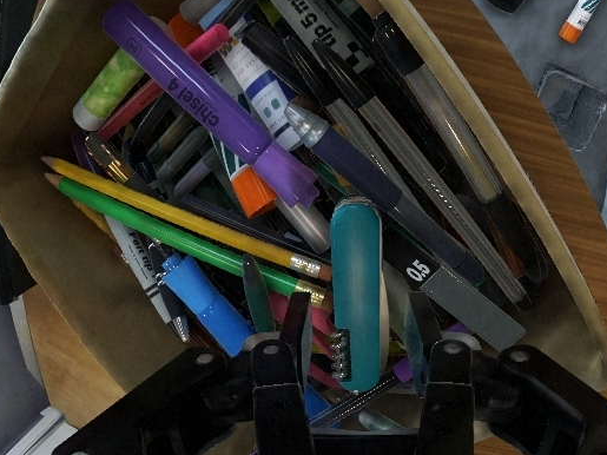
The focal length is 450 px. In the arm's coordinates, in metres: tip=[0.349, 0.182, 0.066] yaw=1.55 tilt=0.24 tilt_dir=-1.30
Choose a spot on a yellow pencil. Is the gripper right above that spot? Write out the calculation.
Yellow pencil: pixel (263, 250)
Where the gripper would land: (361, 302)
Error right in the image ≈ -0.048 m
Error up in the image ≈ 0.010 m
Image right, in the arm's axes = (cos(yaw), sin(yaw)) = (cos(1.55), sin(1.55)) = (0.021, 1.000)
Image up, in the arm's axes = (-sin(yaw), cos(yaw)) = (-1.000, 0.021)
Move = error right × image right + error up × image up = -0.048 × (0.021, 1.000) + 0.010 × (-1.000, 0.021) = (-0.011, -0.048) m
Target = tip + move = (0.349, 0.182) + (-0.011, -0.048) = (0.338, 0.134) m
Distance to move = √((-0.011)² + (-0.048)²) = 0.049 m
Lined up (within 0.02 m)? 0.049 ≥ 0.02, so no
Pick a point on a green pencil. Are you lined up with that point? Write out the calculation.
Green pencil: pixel (210, 252)
Where the gripper would land: (361, 302)
Error right in the image ≈ -0.071 m
Error up in the image ≈ 0.010 m
Image right, in the arm's axes = (cos(yaw), sin(yaw)) = (cos(1.55), sin(1.55)) = (0.021, 1.000)
Image up, in the arm's axes = (-sin(yaw), cos(yaw)) = (-1.000, 0.021)
Move = error right × image right + error up × image up = -0.071 × (0.021, 1.000) + 0.010 × (-1.000, 0.021) = (-0.011, -0.071) m
Target = tip + move = (0.349, 0.182) + (-0.011, -0.071) = (0.338, 0.111) m
Distance to move = √((-0.011)² + (-0.071)²) = 0.072 m
Lined up (within 0.02 m)? 0.072 ≥ 0.02, so no
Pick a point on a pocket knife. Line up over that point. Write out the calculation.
Pocket knife: pixel (363, 237)
Where the gripper would land: (361, 302)
Error right in the image ≈ 0.000 m
Error up in the image ≈ 0.028 m
Image right, in the arm's axes = (cos(yaw), sin(yaw)) = (cos(1.55), sin(1.55)) = (0.021, 1.000)
Image up, in the arm's axes = (-sin(yaw), cos(yaw)) = (-1.000, 0.021)
Move = error right × image right + error up × image up = 0.000 × (0.021, 1.000) + 0.028 × (-1.000, 0.021) = (-0.028, 0.001) m
Target = tip + move = (0.349, 0.182) + (-0.028, 0.001) = (0.321, 0.183) m
Distance to move = √((-0.028)² + 0.001²) = 0.028 m
Lined up before the move (within 0.02 m)? 0.028 ≥ 0.02, so no
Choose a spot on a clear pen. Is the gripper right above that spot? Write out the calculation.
Clear pen: pixel (503, 277)
Where the gripper would land: (361, 302)
Error right in the image ≈ 0.056 m
Error up in the image ≈ 0.007 m
Image right, in the arm's axes = (cos(yaw), sin(yaw)) = (cos(1.55), sin(1.55)) = (0.021, 1.000)
Image up, in the arm's axes = (-sin(yaw), cos(yaw)) = (-1.000, 0.021)
Move = error right × image right + error up × image up = 0.056 × (0.021, 1.000) + 0.007 × (-1.000, 0.021) = (-0.006, 0.056) m
Target = tip + move = (0.349, 0.182) + (-0.006, 0.056) = (0.343, 0.238) m
Distance to move = √((-0.006)² + 0.056²) = 0.056 m
Lined up (within 0.02 m)? 0.056 ≥ 0.02, so no
